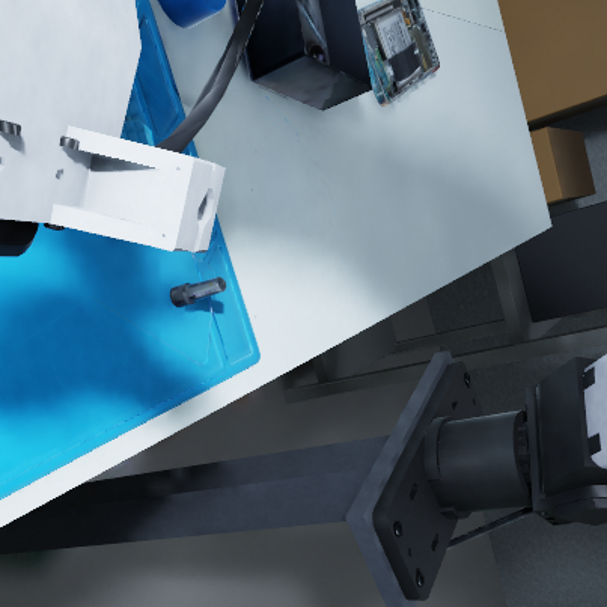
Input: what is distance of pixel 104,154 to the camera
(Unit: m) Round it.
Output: 0.18 m.
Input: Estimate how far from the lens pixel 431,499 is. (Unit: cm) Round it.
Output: 56 cm.
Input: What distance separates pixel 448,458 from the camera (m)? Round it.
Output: 0.56 m.
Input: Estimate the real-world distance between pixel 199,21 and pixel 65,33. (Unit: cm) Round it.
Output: 32 cm.
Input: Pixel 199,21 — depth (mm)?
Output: 476 mm.
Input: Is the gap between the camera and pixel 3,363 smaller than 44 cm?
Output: Yes.
